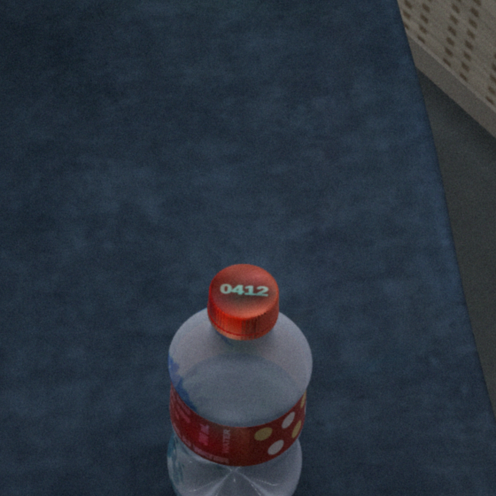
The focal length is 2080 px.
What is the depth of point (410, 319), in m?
1.052
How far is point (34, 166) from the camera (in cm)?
111.7
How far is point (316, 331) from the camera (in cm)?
104.8
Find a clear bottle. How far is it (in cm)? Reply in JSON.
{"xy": [238, 484], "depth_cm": 94.3}
